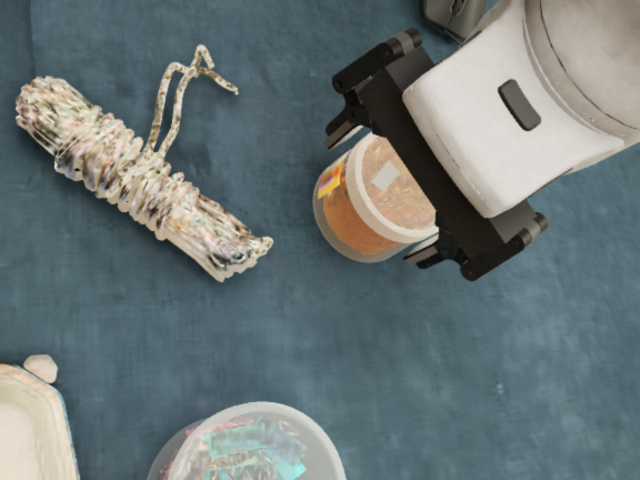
Looking at this photo, would you say the coiled rope at (81, 137) is nearer to the camera than point (618, 111)? True or false?
false

Depth estimate for point (99, 158), please. Use cm. Use a full sentence.
Judging by eye, point (99, 158) is 44.2cm from the camera.

Give me the depth of point (638, 87). Use cm. Use a full sentence.
The distance from the camera to point (638, 87) is 27.2cm.

Where along the depth axis is point (461, 149), counting from the camera (cm)? Use a full sentence.
The camera depth at point (461, 149) is 28.2cm.

Depth reading at point (556, 125) (cm)? Use a full sentence.
Along the camera's viewing axis, point (556, 125) is 29.0cm out.

